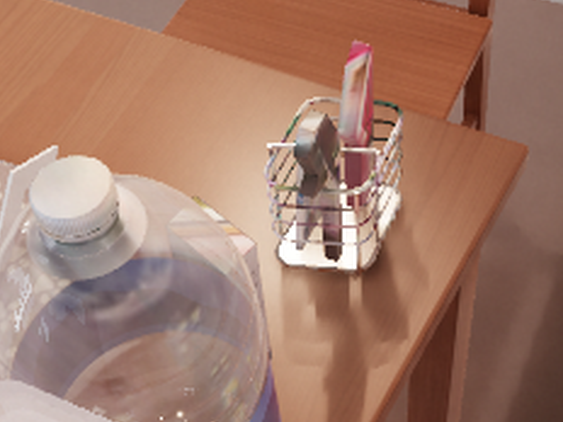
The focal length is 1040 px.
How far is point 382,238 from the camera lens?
0.837m

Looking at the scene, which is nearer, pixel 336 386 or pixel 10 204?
pixel 10 204

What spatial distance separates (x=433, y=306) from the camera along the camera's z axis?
803 mm

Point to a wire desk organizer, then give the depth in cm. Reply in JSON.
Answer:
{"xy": [355, 258], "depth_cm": 83.0}

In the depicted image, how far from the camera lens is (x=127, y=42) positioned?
101.1 cm

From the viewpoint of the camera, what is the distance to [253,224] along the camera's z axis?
864 millimetres

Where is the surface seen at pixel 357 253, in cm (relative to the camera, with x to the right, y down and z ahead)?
(5.9, 3.3, 80.0)

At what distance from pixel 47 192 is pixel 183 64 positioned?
20.95 inches

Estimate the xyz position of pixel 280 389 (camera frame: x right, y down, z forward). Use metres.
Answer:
(-0.001, 0.131, 0.770)

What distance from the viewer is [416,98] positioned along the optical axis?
4.419 ft

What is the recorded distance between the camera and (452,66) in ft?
4.516

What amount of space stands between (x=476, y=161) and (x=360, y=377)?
0.751ft

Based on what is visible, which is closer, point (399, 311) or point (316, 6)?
point (399, 311)

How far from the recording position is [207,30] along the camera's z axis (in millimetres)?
1456

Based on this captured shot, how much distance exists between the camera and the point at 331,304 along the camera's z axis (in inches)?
31.94

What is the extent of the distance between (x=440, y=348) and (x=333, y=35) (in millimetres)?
534

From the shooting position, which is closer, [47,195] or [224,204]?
[47,195]

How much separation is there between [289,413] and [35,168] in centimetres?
31.9
